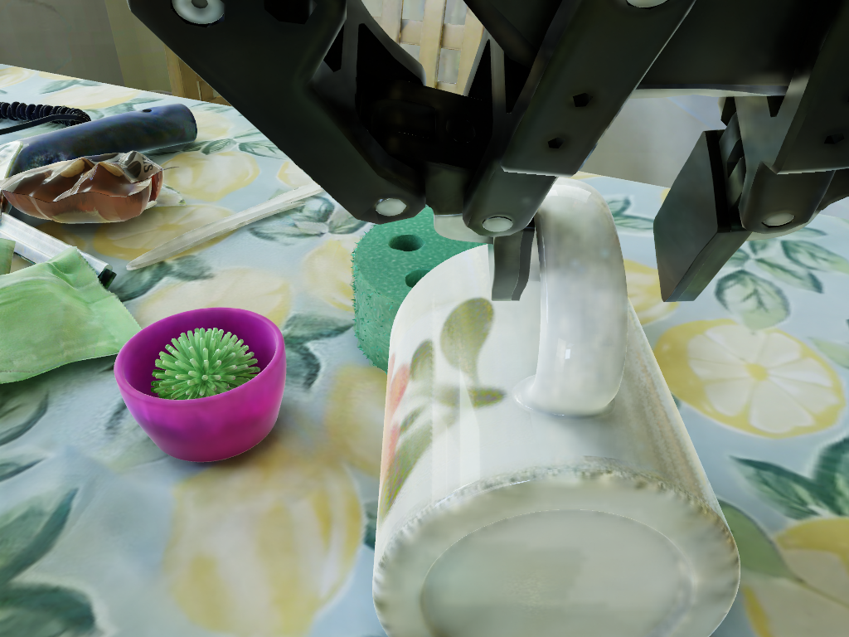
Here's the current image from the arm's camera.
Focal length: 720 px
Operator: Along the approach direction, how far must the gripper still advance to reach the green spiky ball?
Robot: 9.2 centimetres
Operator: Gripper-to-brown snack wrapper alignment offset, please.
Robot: left 22.6 centimetres, then up 12.9 centimetres
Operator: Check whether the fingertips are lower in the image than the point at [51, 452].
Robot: no
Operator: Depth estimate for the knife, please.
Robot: 40.5 centimetres
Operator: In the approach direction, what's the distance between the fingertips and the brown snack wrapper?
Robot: 17.5 centimetres
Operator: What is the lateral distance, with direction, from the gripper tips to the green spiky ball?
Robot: left 11.4 centimetres
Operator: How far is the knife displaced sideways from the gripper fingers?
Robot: left 16.3 centimetres
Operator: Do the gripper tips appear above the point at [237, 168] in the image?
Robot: no
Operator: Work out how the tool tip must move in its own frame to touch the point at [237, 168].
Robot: left 17.1 centimetres, then up 20.0 centimetres, then forward 25.8 centimetres
